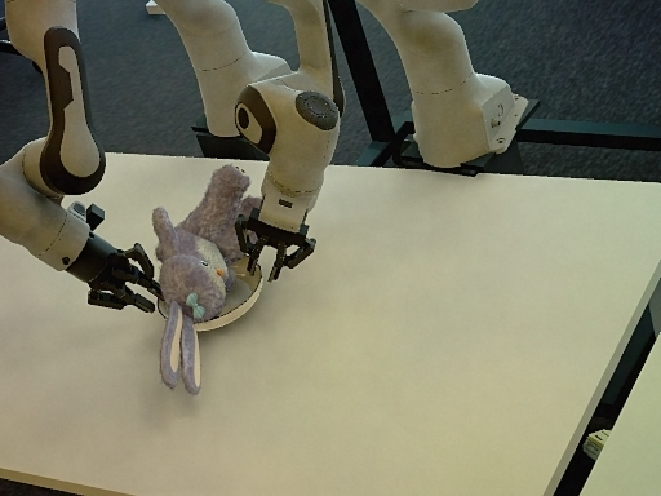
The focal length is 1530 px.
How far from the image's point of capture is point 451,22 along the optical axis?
2527 mm

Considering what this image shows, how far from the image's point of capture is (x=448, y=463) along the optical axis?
6.751ft

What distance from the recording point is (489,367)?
2.188 meters

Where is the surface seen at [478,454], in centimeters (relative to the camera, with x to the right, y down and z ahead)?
(19.9, 27.7, 205.5)

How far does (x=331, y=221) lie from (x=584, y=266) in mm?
487

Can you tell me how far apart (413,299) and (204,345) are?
13.48 inches

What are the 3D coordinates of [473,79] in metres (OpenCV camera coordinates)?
(0.240, -0.283, 2.565)

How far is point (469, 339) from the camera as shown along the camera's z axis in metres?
2.252

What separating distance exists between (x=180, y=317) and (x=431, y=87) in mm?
580

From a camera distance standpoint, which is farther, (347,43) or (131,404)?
(347,43)

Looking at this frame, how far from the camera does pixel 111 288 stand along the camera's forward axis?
244.8 cm

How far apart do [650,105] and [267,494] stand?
7.225 ft

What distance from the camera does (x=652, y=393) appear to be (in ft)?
6.737

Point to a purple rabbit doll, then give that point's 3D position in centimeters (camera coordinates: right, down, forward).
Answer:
(203, 280), at (-19.7, 5.1, 236.3)

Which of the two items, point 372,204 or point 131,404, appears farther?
point 372,204

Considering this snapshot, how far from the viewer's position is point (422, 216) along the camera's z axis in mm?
2537

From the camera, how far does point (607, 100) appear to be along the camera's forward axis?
13.308 ft

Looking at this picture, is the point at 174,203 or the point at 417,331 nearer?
the point at 417,331
